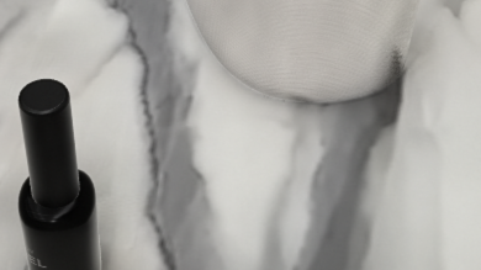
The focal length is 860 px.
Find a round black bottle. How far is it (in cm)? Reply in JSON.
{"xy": [68, 259], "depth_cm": 28.5}
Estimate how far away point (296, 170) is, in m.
0.347
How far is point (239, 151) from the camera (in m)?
0.354
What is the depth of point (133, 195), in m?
0.336
